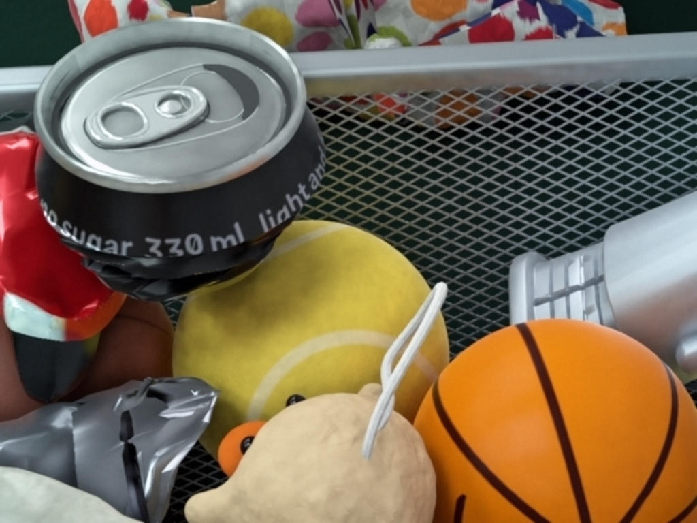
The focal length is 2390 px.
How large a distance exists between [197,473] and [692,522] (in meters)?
0.120

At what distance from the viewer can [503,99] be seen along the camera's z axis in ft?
2.020

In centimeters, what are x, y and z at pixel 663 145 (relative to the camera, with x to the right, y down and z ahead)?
(8.0, -3.0, 60.9)

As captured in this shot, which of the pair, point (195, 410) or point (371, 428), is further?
point (195, 410)

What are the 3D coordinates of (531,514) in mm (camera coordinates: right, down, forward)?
(35, 49, 459)

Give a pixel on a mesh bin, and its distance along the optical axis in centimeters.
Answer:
[384,64], 51.5 centimeters

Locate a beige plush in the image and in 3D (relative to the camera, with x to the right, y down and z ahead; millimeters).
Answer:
(308,466), at (-8, 38, 444)

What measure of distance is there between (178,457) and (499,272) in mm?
134

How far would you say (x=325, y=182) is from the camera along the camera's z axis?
23.87 inches

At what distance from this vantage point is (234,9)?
0.578 metres

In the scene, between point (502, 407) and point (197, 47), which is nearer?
point (502, 407)

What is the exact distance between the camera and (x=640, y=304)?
49.8 cm

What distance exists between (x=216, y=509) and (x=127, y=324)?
6.7 centimetres

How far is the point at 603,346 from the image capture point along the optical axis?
473mm

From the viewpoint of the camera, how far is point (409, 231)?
0.591 m

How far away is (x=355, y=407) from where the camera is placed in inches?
17.87

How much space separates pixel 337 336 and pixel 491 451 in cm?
4.5

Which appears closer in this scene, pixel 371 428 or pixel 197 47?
pixel 371 428

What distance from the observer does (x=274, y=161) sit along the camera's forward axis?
1.534 ft
